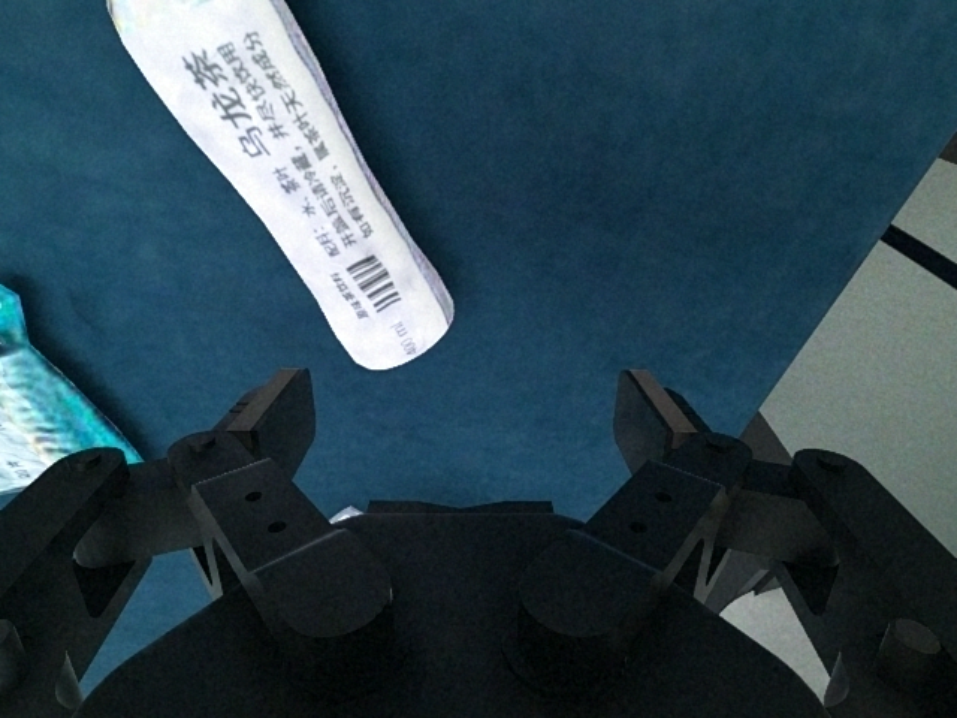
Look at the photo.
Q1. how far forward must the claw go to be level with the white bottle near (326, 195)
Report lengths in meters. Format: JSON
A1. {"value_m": 0.097}

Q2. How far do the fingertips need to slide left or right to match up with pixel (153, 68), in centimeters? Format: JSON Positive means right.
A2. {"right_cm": -11.5}

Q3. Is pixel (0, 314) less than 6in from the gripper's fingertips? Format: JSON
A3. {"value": false}

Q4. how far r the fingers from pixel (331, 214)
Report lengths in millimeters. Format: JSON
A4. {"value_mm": 121}

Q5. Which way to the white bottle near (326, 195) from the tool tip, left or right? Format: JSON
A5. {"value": "left"}

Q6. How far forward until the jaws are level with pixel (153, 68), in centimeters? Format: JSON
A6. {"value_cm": 8.2}

